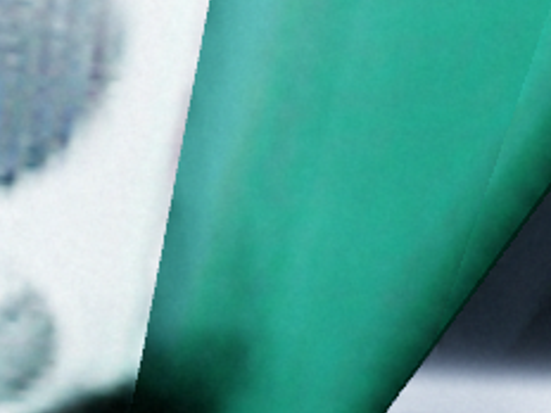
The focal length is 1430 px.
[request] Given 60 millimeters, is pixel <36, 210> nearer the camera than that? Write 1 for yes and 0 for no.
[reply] 0
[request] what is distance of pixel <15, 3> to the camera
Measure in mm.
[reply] ~75 millimeters
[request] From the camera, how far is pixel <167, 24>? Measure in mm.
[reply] ~77 millimeters
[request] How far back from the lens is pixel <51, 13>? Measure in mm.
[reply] ~75 millimeters
